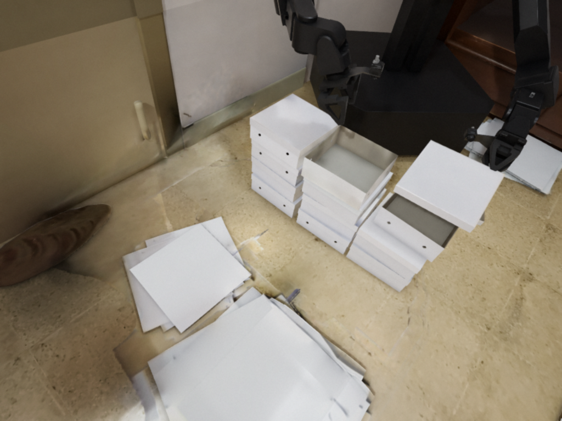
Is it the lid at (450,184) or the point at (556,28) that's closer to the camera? lid at (450,184)
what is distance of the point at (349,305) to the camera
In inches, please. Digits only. 38.3
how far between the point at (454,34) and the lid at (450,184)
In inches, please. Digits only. 45.2
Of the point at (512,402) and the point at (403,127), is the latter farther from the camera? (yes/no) yes
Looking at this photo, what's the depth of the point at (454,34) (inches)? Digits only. 61.3
